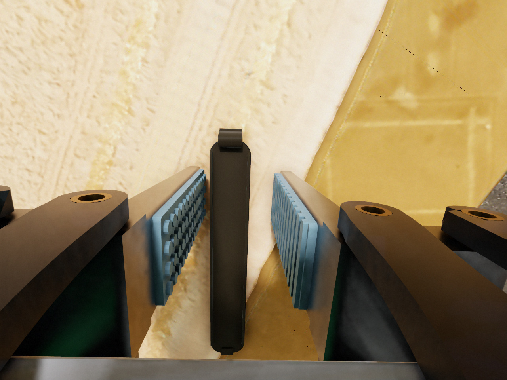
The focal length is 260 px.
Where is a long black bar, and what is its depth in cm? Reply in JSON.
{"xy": [226, 251], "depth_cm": 12.2}
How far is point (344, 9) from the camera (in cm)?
10.1
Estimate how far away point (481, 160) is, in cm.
12.2
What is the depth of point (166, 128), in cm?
11.0
